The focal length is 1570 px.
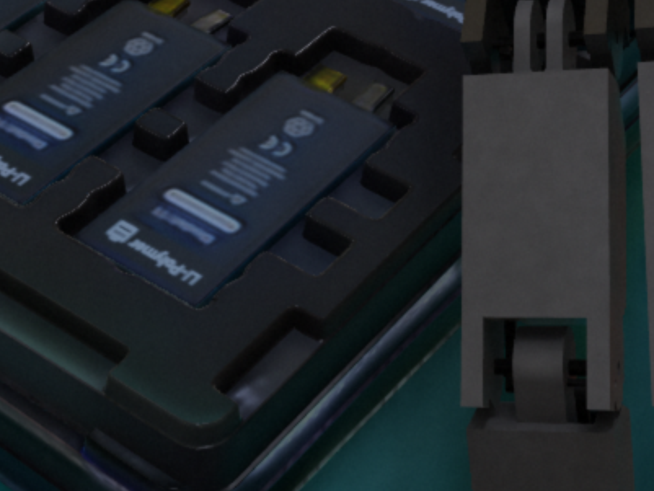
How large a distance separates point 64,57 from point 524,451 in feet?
0.817

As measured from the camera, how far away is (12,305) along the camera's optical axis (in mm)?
411

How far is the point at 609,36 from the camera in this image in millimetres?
285

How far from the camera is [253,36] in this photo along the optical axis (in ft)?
1.614

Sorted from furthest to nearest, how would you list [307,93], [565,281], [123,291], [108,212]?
[307,93] > [108,212] > [123,291] > [565,281]

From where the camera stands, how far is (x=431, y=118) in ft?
1.535

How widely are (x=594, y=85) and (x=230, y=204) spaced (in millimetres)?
175

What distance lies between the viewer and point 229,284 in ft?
1.353

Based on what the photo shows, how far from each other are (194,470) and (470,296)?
0.407ft

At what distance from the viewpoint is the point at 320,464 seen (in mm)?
443

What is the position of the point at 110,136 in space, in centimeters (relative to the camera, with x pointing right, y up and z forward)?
(-6.4, 3.2, 45.8)

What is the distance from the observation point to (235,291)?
1.347ft

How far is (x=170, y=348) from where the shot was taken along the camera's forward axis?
0.395 meters

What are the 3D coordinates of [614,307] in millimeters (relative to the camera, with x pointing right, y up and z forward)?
(51, -11, 284)

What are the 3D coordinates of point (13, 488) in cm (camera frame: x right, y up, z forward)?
(-8.6, -6.7, 43.0)

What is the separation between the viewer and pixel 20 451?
421 millimetres

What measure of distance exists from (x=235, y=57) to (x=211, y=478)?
0.149 meters

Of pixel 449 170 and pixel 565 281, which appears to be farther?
pixel 449 170

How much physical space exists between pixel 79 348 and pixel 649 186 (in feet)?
0.576

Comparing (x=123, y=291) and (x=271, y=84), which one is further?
(x=271, y=84)

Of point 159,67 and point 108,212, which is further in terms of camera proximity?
point 159,67

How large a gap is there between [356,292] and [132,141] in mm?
92

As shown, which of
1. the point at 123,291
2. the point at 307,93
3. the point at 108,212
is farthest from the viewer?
the point at 307,93
